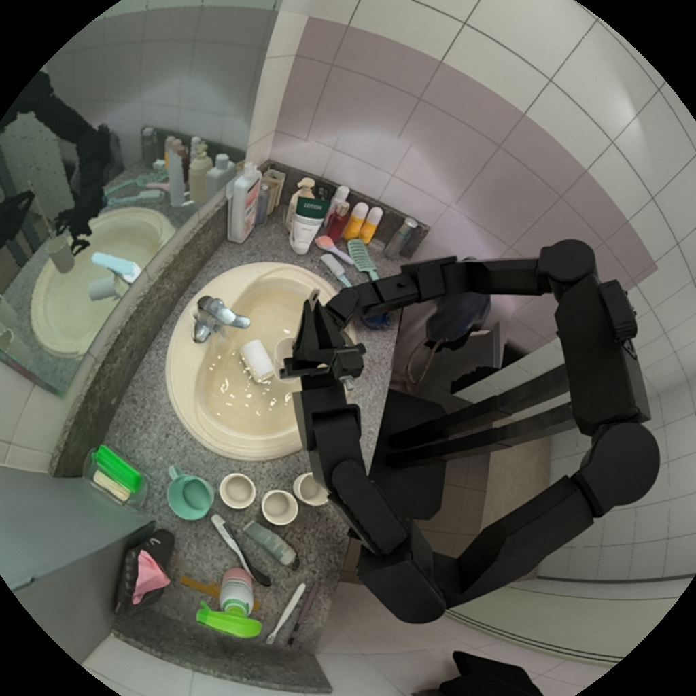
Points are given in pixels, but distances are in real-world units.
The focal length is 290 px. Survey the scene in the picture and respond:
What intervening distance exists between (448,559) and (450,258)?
2.282 feet

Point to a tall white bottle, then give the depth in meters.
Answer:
(243, 204), 0.661 meters

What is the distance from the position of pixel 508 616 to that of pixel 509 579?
0.951 metres

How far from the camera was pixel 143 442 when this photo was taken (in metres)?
0.480

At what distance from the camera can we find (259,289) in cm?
78.1

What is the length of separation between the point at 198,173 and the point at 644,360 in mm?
2049

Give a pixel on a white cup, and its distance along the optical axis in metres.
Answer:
(277,512), 0.518 metres

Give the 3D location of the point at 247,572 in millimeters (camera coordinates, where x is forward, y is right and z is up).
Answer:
(425, -201, -450)

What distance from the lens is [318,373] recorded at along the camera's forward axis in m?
0.330

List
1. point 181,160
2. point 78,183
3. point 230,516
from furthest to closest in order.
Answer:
1. point 230,516
2. point 181,160
3. point 78,183

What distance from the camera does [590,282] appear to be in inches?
14.76

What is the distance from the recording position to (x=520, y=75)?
0.377 meters

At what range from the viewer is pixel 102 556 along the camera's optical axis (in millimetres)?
198

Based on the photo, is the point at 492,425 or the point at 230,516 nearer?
the point at 230,516

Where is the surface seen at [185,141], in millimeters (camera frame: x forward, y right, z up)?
(363, -293, 374)

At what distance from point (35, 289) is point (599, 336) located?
0.812 metres

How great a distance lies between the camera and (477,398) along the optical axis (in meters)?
1.776

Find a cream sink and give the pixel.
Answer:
[270,274]

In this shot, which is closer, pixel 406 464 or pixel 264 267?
pixel 264 267

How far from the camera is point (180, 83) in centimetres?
24.9
